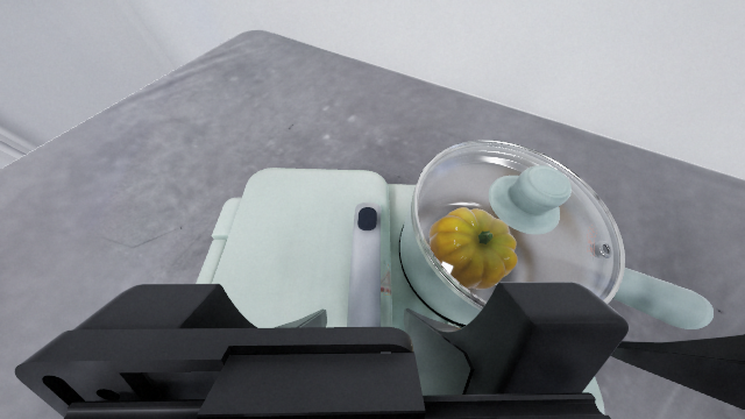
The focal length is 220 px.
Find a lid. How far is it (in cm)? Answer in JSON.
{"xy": [503, 214], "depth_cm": 15.5}
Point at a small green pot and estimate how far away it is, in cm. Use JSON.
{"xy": [441, 288], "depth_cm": 16.6}
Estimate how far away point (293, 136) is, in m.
0.412
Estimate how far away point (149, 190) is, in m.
0.347
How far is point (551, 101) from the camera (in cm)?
43.6
